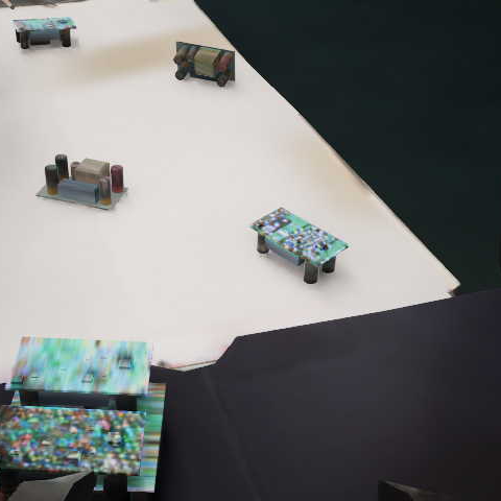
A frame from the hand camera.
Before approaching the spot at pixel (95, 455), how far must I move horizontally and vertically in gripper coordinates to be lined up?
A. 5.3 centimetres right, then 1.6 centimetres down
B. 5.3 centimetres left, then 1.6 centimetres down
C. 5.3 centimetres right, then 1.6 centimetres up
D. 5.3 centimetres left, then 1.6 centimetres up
B. 5.3 centimetres left, then 1.6 centimetres down
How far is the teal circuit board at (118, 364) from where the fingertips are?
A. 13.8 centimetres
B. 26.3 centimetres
A. 13.8 centimetres
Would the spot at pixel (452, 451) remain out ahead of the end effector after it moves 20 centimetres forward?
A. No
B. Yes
A. No
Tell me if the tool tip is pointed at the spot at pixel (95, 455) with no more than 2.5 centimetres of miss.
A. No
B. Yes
A. No
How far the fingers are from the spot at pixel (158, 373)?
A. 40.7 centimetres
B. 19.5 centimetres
B. 19.5 centimetres
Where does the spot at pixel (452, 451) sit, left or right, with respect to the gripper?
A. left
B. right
B. right
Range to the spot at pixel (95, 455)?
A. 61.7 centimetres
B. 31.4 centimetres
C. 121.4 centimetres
B. 31.4 centimetres
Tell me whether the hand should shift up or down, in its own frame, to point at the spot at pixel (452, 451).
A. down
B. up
A. down
